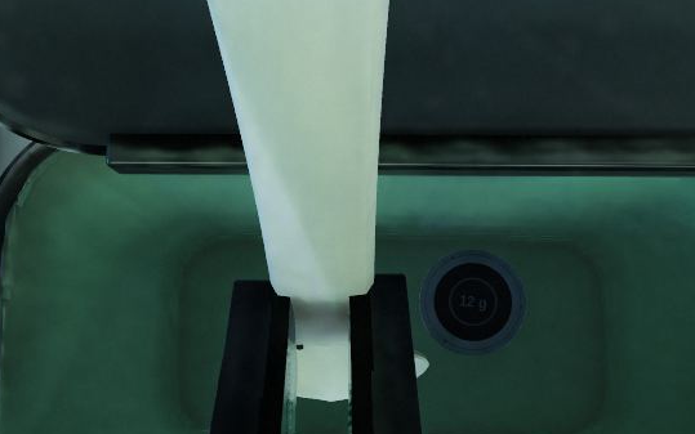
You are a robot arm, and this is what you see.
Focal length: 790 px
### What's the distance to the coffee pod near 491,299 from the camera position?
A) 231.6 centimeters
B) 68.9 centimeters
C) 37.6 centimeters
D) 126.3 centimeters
C

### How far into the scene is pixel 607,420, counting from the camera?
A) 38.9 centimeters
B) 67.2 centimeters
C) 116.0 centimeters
A

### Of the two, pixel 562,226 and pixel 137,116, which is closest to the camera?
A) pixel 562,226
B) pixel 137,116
B

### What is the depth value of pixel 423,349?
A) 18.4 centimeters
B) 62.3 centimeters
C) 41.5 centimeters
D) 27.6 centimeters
C

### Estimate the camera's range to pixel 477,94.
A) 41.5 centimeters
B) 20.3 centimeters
B

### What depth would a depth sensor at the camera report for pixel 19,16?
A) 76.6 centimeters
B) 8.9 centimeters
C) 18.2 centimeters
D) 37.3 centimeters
C

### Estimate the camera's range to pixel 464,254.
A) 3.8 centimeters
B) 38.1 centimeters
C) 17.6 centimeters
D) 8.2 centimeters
B

